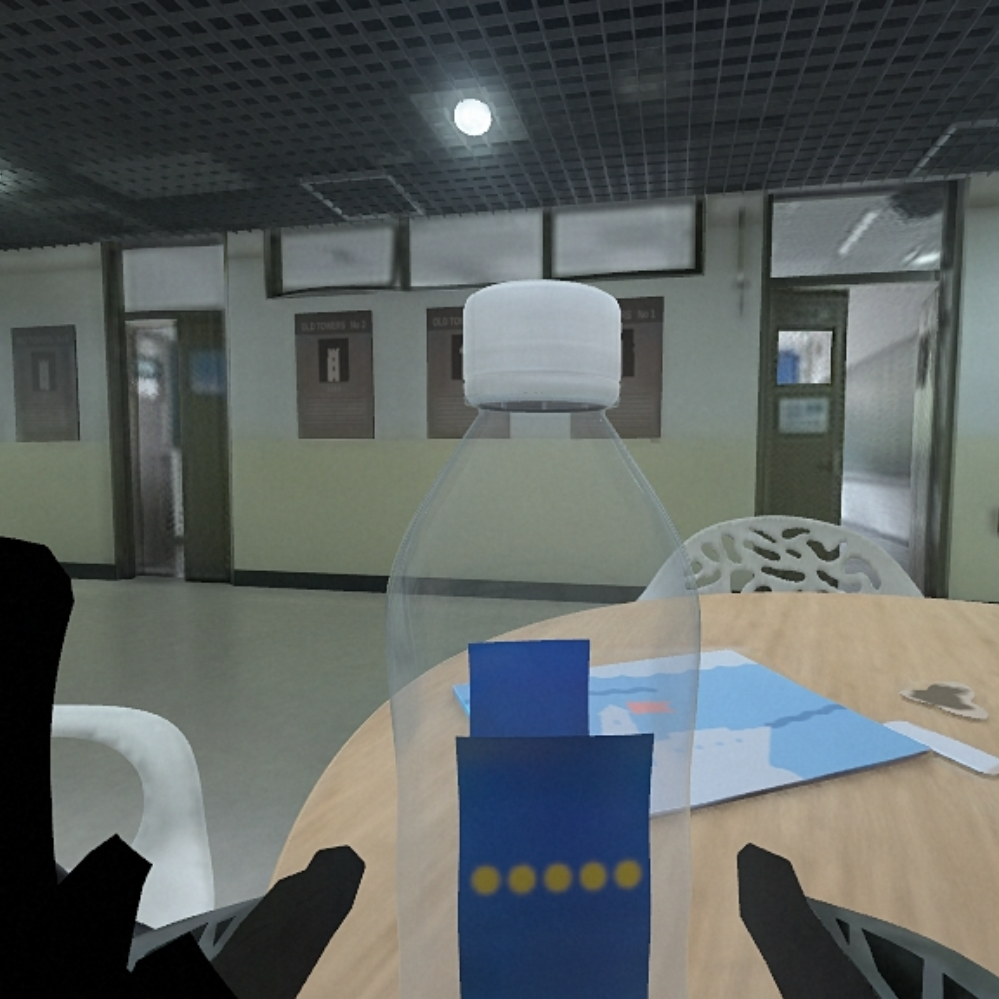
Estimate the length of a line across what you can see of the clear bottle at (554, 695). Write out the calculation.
Real span ≈ 5.5 cm
Edges: (388, 695), (697, 695)
Span in pixels = 697 - 388 = 309 px
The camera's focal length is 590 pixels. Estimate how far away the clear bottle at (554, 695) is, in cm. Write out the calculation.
Distance from the camera = focal length * real span / span in pixels = 590 * 5.5 / 309 = 10.5 cm
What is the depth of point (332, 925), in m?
0.11
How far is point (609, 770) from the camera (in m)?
0.10
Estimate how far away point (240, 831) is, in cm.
157.4
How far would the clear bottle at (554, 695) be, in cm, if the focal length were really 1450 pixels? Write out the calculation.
Distance from the camera = focal length * real span / span in pixels = 1450 * 5.5 / 309 = 25.8 cm
